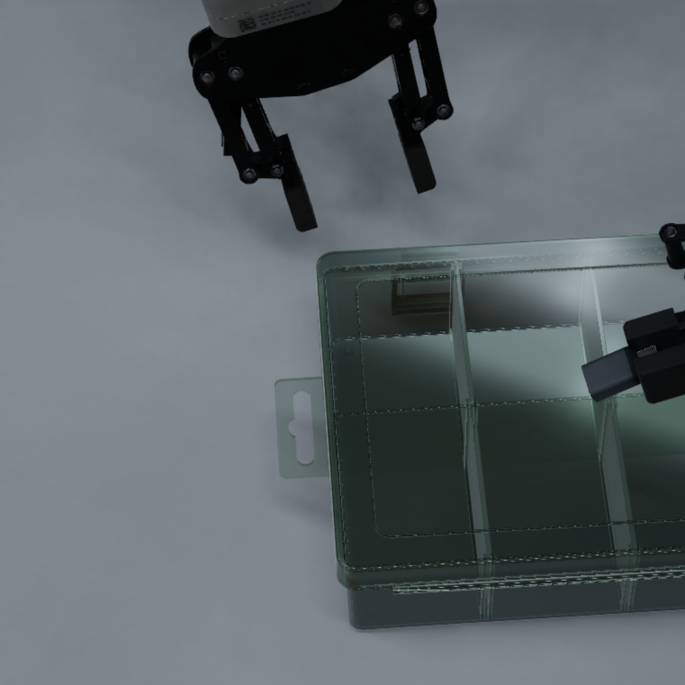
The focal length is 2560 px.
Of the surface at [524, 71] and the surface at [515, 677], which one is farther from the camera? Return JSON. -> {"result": "surface at [524, 71]"}
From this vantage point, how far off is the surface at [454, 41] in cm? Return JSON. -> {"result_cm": 104.5}
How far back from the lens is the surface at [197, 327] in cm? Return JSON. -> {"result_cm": 95.9}
